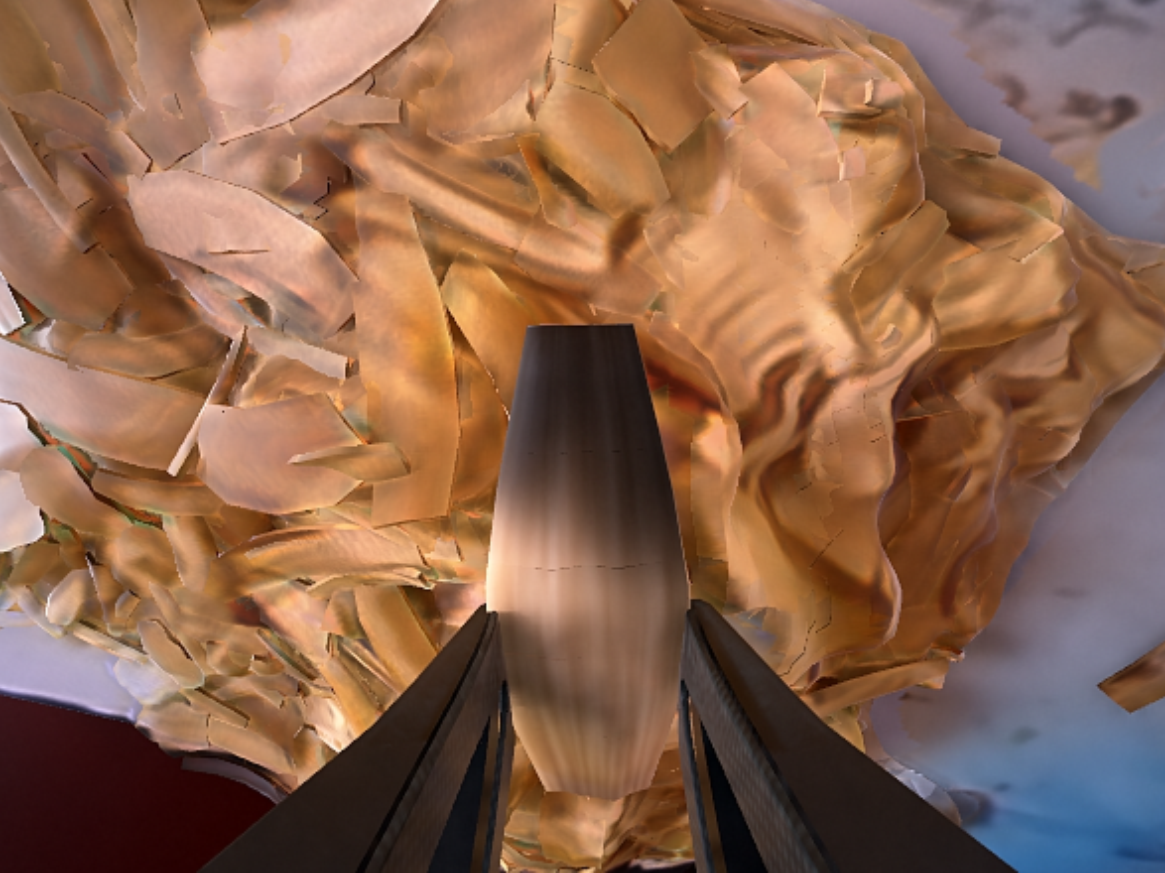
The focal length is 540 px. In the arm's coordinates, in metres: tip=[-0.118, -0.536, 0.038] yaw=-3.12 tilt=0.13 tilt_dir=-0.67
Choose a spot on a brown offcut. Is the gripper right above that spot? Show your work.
Brown offcut: at (1162, 665)
Spot straight below the gripper: (599, 548)
Gap right in the image ≈ 0.170 m
Gap up in the image ≈ -0.068 m
Image right, in the arm's axes = (cos(yaw), sin(yaw)) = (cos(-3.12), sin(-3.12)) = (-1.000, -0.022)
Image up, in the arm's axes = (-sin(yaw), cos(yaw)) = (0.022, -1.000)
Move = gap right × image right + gap up × image up = 0.170 × (-1.000, -0.022) + (-0.068) × (0.022, -1.000) = (-0.171, 0.064) m
Target = tip + move = (-0.118, -0.536) + (-0.171, 0.064) = (-0.289, -0.472) m
Length of the move = √((-0.171)² + 0.064²) = 0.183 m
Lined up (within 0.02 m)? 0.183 ≥ 0.02, so no
